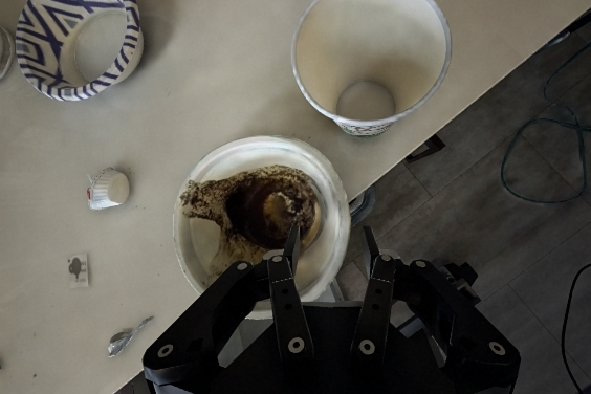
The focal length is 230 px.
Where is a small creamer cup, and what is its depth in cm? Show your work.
Position in the image: (116, 187)
Endpoints: (102, 170), (112, 206)
Span in pixels = √((112 - 102)² + (206 - 170)²) = 37 px
Actual span ≈ 4.3 cm
Depth = focal length · actual span / span in pixels = 230 · 4.3 / 37 = 26.7 cm
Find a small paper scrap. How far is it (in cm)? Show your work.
Position in the image: (74, 277)
Endpoints: (76, 254), (79, 287)
Span in pixels = √((79 - 76)² + (287 - 254)²) = 33 px
Actual span ≈ 3.8 cm
Depth = focal length · actual span / span in pixels = 230 · 3.8 / 33 = 26.5 cm
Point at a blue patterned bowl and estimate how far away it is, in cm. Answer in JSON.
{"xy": [71, 60], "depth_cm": 29.1}
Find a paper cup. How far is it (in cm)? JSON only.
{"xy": [381, 56], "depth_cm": 19.5}
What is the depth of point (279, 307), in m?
0.100
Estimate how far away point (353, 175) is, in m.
0.240
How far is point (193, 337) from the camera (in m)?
0.091
